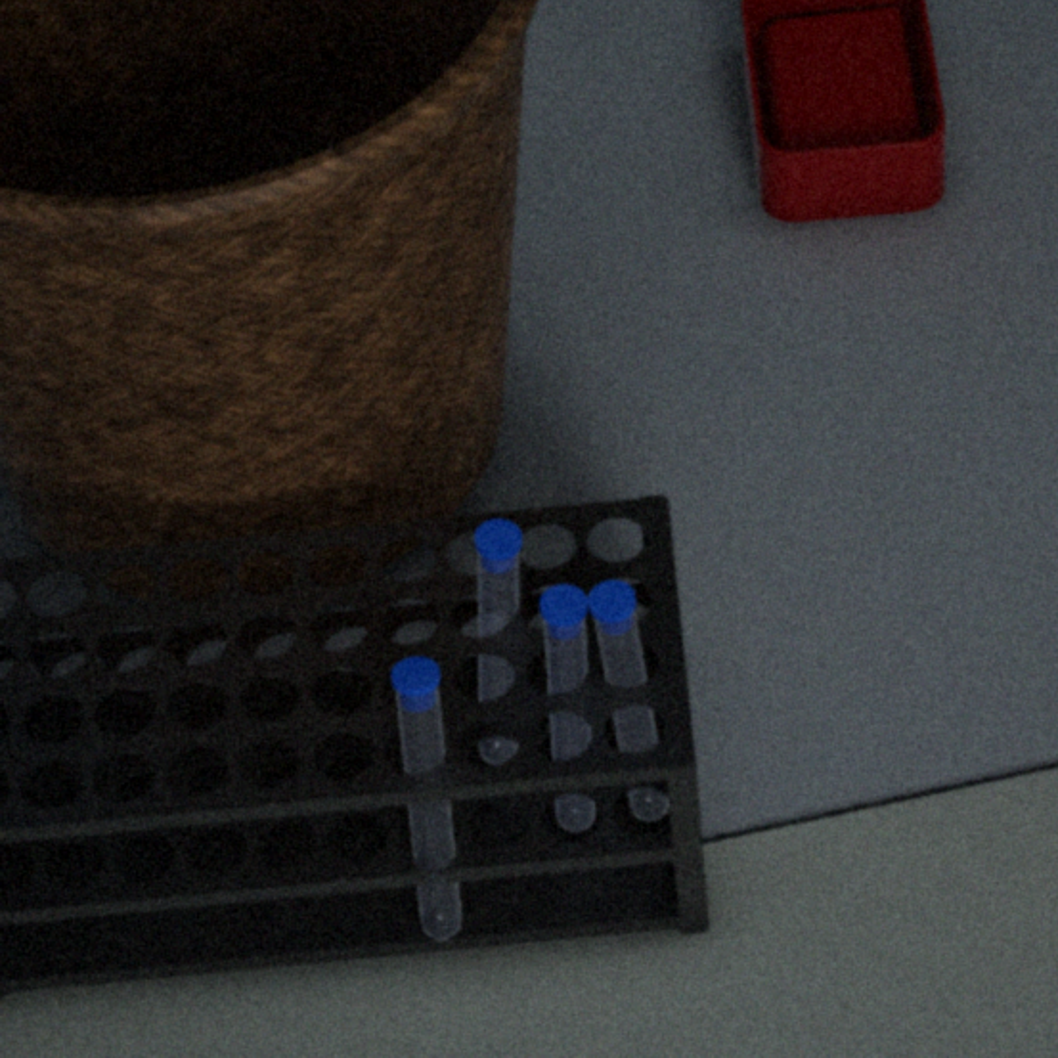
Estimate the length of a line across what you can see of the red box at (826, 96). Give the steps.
Actual span: about 7.7 cm
Opposite edges: (748, 104), (939, 86)
Span in the image = sqrt((939 - 748)^2 + (104 - 86)^2) = 192 px
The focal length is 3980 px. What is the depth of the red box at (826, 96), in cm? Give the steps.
Depth = focal length * actual span / span in the image = 3980 * 7.7 / 192 = 159.6 cm
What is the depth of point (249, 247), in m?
1.30
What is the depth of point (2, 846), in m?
1.36
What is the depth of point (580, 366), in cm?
155.5
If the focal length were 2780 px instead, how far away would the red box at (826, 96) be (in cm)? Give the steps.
Depth = focal length * actual span / span in the image = 2780 * 7.7 / 192 = 111.5 cm
